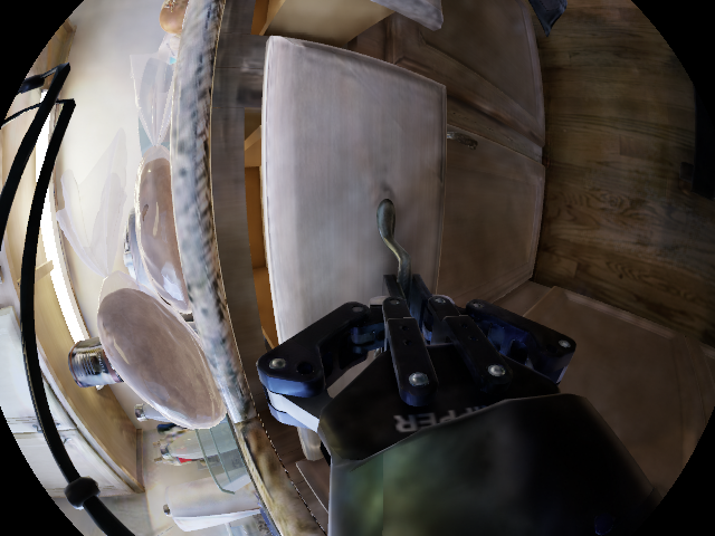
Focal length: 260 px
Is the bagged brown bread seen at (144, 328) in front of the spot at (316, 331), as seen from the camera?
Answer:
No
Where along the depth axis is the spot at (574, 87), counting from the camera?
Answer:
18.7 in
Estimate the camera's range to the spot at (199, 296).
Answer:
6.9 in
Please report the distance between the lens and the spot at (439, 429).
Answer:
1.5 in
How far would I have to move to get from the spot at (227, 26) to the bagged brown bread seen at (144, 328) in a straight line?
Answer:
12.1 in
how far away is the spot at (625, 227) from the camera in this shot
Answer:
18.5 in
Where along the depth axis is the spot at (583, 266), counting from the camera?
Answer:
23.9 in
